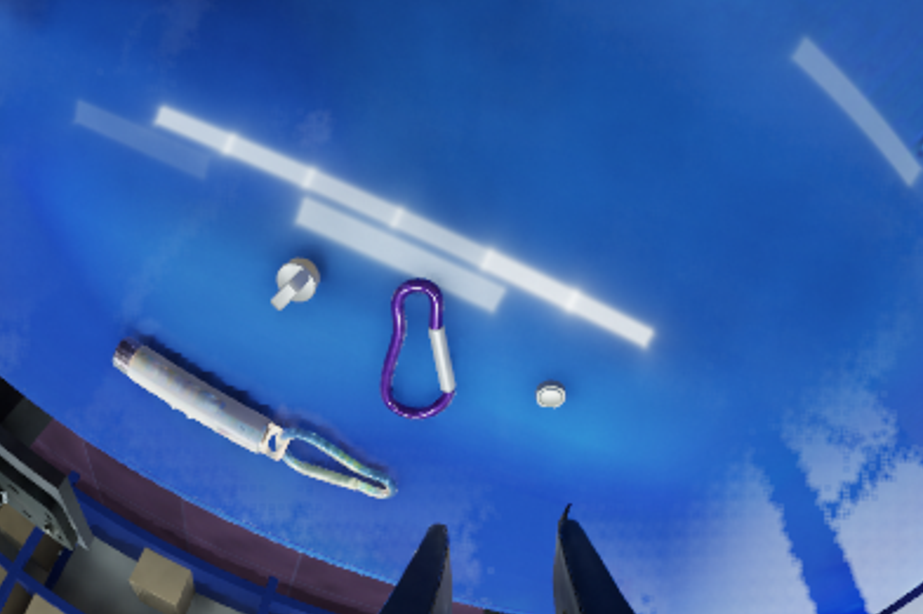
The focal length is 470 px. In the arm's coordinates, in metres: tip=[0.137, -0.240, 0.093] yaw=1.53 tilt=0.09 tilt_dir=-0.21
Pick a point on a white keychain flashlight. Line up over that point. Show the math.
White keychain flashlight: pixel (250, 431)
Going straight down, the gripper lands at: (506, 396)
Gap right in the picture ≈ -0.084 m
Gap up in the picture ≈ -0.011 m
Picture right, in the arm's axes = (cos(yaw), sin(yaw)) = (cos(1.53), sin(1.53)) = (0.041, 0.999)
Picture up, in the arm's axes = (-sin(yaw), cos(yaw)) = (-0.999, 0.041)
Move = gap right × picture right + gap up × picture up = -0.084 × (0.041, 0.999) + (-0.011) × (-0.999, 0.041) = (0.008, -0.084) m
New position = tip + move = (0.137, -0.240) + (0.008, -0.084) = (0.145, -0.324) m
Length of the move = √(0.008² + (-0.084)²) = 0.084 m
Lined up to begin with (within 0.02 m)? 0.084 ≥ 0.02, so no
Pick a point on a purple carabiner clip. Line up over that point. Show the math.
Purple carabiner clip: pixel (399, 309)
Going straight down, the gripper lands at: (506, 396)
Gap right in the picture ≈ -0.027 m
Gap up in the picture ≈ 0.032 m
Picture right, in the arm's axes = (cos(yaw), sin(yaw)) = (cos(1.53), sin(1.53)) = (0.041, 0.999)
Picture up, in the arm's axes = (-sin(yaw), cos(yaw)) = (-0.999, 0.041)
Move = gap right × picture right + gap up × picture up = -0.027 × (0.041, 0.999) + 0.032 × (-0.999, 0.041) = (-0.033, -0.026) m
New position = tip + move = (0.137, -0.240) + (-0.033, -0.026) = (0.104, -0.266) m
Length of the move = √((-0.033)² + (-0.026)²) = 0.042 m
Lined up to begin with (within 0.02 m)? 0.042 ≥ 0.02, so no
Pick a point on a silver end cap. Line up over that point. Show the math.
Silver end cap: pixel (297, 283)
Going straight down, the gripper lands at: (506, 396)
Gap right in the picture ≈ -0.051 m
Gap up in the picture ≈ 0.043 m
Picture right, in the arm's axes = (cos(yaw), sin(yaw)) = (cos(1.53), sin(1.53)) = (0.041, 0.999)
Picture up, in the arm's axes = (-sin(yaw), cos(yaw)) = (-0.999, 0.041)
Move = gap right × picture right + gap up × picture up = -0.051 × (0.041, 0.999) + 0.043 × (-0.999, 0.041) = (-0.045, -0.049) m
New position = tip + move = (0.137, -0.240) + (-0.045, -0.049) = (0.092, -0.289) m
Length of the move = √((-0.045)² + (-0.049)²) = 0.067 m
Lined up to begin with (within 0.02 m)? 0.067 ≥ 0.02, so no
